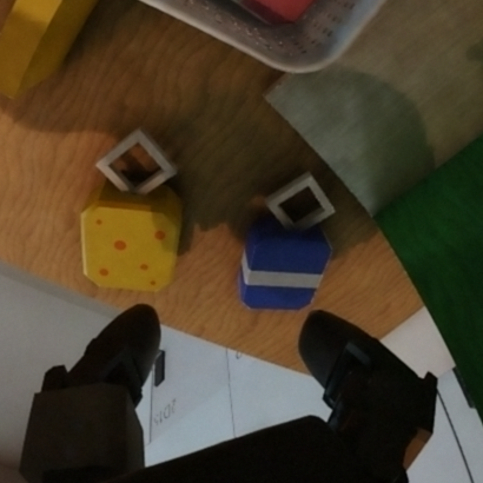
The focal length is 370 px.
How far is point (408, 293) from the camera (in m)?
0.25
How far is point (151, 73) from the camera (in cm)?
13.2
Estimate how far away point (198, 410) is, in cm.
79.2
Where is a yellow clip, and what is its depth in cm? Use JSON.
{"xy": [18, 57], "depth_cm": 8.2}
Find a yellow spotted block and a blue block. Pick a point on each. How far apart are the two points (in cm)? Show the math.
Yellow spotted block: at (140, 253), depth ≈ 16.9 cm
Blue block: at (298, 246), depth ≈ 18.1 cm
Offset in the image plane ≈ 7.6 cm
Depth offset = 18.1 - 16.9 = 1.2 cm
Straight-line distance = √(offset in the image plane² + depth offset²) = √(7.6² + 1.2²) = 7.7 cm
